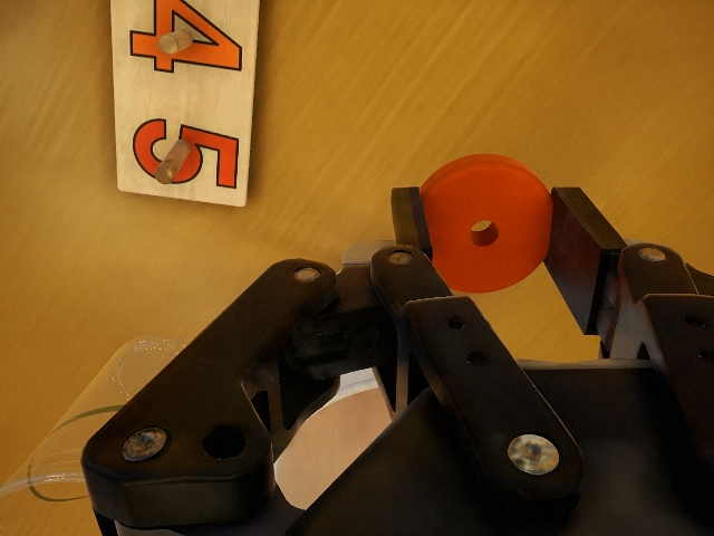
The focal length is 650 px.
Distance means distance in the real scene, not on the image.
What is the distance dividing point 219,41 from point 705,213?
0.719ft

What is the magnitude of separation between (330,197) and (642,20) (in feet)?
0.46

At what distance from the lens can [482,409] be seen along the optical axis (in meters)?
0.08

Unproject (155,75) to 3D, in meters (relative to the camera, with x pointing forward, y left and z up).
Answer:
(0.244, 0.076, 0.072)

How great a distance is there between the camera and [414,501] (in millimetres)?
77

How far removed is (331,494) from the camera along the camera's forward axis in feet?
0.26

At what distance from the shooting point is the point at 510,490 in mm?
72

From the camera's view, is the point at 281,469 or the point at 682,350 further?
the point at 281,469

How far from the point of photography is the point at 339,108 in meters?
0.26

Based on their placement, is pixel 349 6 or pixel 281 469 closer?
pixel 281 469

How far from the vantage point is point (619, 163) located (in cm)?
27.5

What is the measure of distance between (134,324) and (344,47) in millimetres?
163

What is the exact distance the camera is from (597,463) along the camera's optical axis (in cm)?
8.1

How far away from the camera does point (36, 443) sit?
0.35m

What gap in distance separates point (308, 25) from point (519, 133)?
0.10m

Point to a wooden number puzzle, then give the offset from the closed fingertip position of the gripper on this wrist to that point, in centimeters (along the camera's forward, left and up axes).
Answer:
[156,96], offset (7.6, 10.9, 5.2)

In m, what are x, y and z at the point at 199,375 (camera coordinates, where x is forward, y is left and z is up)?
(0.094, 0.023, -0.016)
